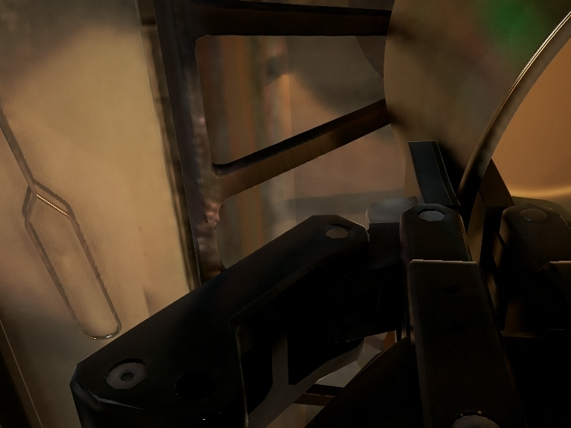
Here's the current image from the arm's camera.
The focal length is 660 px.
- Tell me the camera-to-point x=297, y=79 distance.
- It's 32.5 centimetres away.
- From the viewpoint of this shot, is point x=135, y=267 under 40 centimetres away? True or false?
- True.
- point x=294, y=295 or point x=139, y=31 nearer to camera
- Point x=294, y=295 is in front.
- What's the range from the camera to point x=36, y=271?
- 33.9 centimetres or so.
